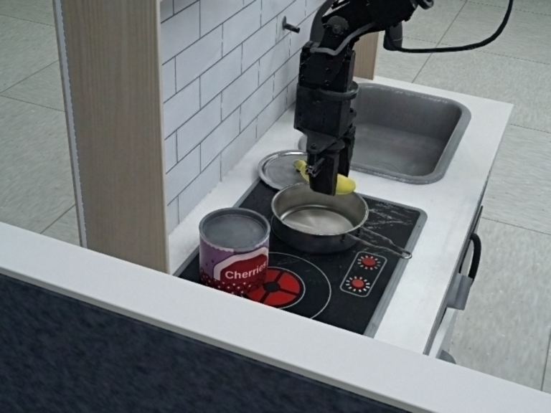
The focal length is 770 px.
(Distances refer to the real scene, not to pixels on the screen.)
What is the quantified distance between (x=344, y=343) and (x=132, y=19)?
30.4 centimetres

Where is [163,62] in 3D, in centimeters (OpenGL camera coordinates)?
(-9.9, 12.7, -67.4)

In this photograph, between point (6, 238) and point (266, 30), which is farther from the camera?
point (266, 30)

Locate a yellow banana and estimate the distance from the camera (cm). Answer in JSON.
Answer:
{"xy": [350, 186], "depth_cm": 76.1}

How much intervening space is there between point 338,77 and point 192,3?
0.491 feet

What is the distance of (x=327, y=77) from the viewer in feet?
2.257

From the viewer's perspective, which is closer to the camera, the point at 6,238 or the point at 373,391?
the point at 373,391

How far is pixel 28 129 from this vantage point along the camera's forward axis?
7.732 ft

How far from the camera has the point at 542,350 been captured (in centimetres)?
164.6

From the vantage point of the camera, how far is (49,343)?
1.070ft

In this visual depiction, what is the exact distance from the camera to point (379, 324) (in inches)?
26.62

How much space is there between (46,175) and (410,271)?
1.600 metres

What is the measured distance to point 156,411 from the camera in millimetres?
323

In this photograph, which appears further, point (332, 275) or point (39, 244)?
point (332, 275)

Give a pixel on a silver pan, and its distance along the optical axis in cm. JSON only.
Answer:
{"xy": [333, 220], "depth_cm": 80.3}

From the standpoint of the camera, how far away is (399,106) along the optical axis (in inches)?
43.13

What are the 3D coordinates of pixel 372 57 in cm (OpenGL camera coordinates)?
(14.0, 21.5, -110.5)

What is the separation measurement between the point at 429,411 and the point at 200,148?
1.868ft

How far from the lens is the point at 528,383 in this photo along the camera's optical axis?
1.564m
